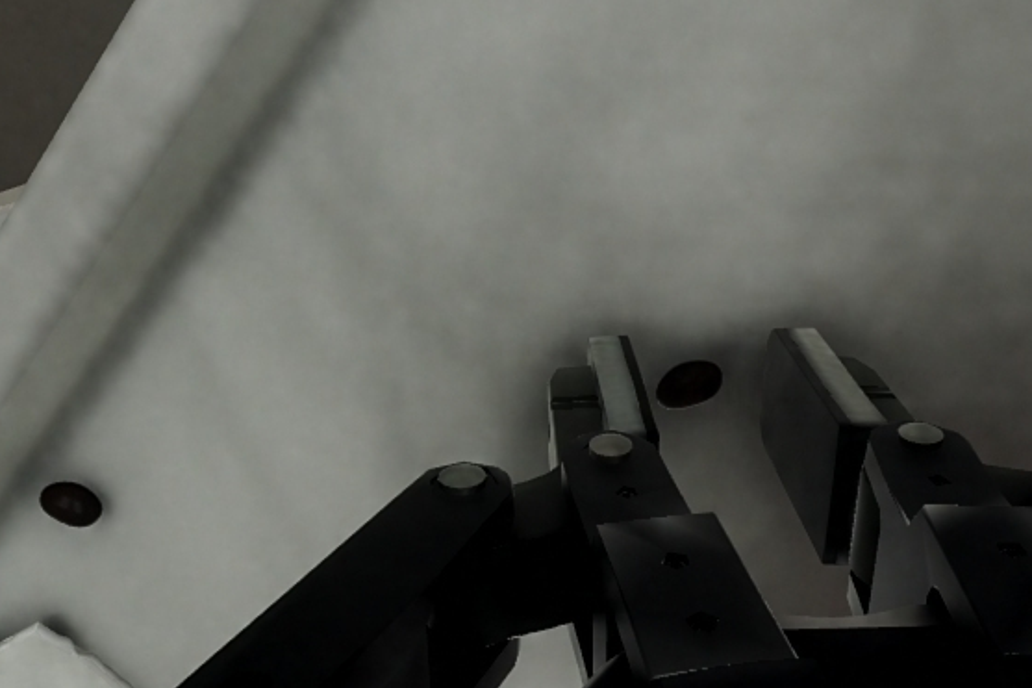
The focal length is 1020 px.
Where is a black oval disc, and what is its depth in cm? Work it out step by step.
Position in the image: (697, 379)
Edge pixels: (655, 392), (722, 375)
Size in pixels = sqrt((722 - 655)^2 + (392 - 375)^2) = 69 px
Physical size: about 1.2 cm
Depth = focal length * physical size / size in pixels = 1020 * 1.2 / 69 = 17.7 cm
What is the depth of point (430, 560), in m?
0.11
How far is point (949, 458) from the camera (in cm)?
12.0
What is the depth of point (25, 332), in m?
0.15
